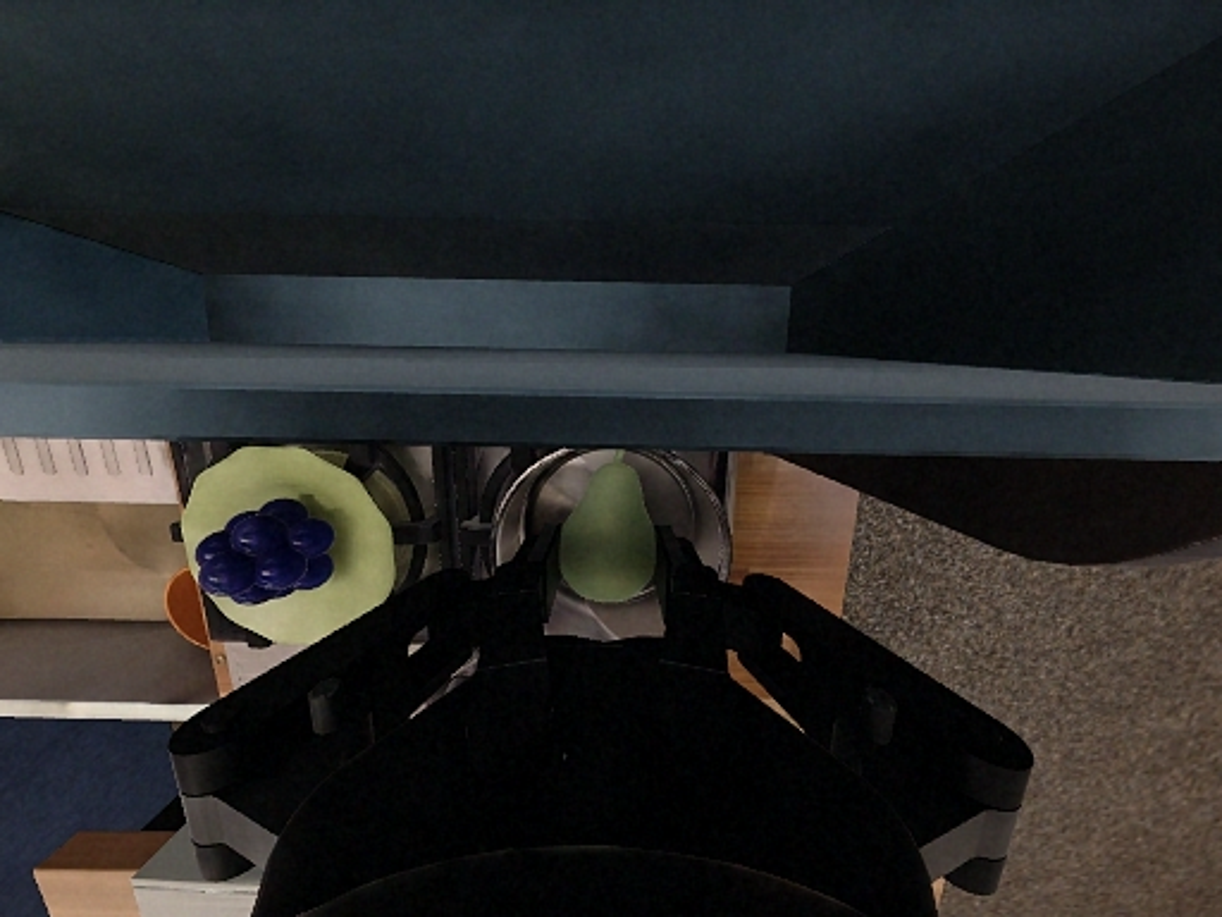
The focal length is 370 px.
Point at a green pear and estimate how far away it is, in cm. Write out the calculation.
Position in the image: (590, 564)
Edges: (607, 463), (607, 601)
Size in pixels = 601 - 463 = 138 px
Real size ≈ 5.3 cm
Distance = focal length * real size / size in pixels = 370 * 5.3 / 138 = 14.2 cm
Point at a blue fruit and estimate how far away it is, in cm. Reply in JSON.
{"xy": [225, 557], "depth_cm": 14.1}
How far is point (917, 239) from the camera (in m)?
0.086
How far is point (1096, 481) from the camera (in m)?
0.063
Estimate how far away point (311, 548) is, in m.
0.157
